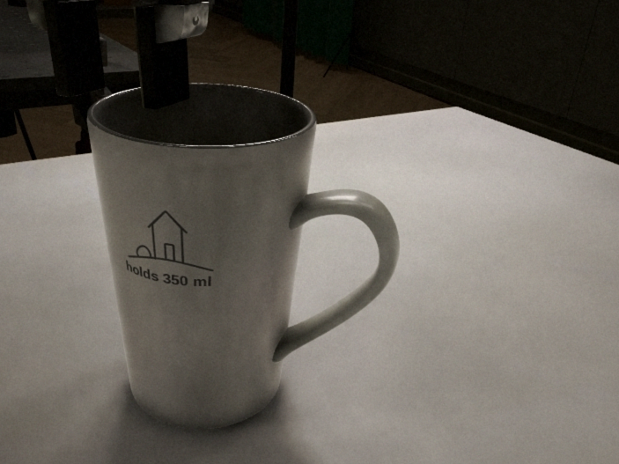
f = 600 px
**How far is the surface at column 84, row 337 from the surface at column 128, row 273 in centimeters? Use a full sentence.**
From the surface at column 84, row 337 to the surface at column 128, row 273 it is 9.9 centimetres.

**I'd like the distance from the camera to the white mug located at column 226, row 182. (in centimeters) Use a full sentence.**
The depth of the white mug located at column 226, row 182 is 19.6 centimetres.

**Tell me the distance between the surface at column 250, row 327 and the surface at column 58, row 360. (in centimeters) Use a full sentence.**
Taking depth into account, the surface at column 250, row 327 and the surface at column 58, row 360 are 11.2 centimetres apart.

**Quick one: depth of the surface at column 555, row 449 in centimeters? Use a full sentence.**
The surface at column 555, row 449 is at a depth of 25.7 centimetres.

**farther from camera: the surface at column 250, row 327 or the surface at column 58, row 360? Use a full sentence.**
Of the surface at column 250, row 327 and the surface at column 58, row 360, the camera is farther from the surface at column 58, row 360.

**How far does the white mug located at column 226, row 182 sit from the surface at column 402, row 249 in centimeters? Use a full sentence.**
The surface at column 402, row 249 and the white mug located at column 226, row 182 sit about 23.3 centimetres from each other.

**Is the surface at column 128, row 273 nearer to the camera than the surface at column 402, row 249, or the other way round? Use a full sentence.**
Between the surface at column 128, row 273 and the surface at column 402, row 249, the nearer to the camera turns out to be the surface at column 128, row 273.

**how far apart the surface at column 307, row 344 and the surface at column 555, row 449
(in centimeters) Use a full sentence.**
The surface at column 555, row 449 lies at a distance from the surface at column 307, row 344 of about 12.2 centimetres.

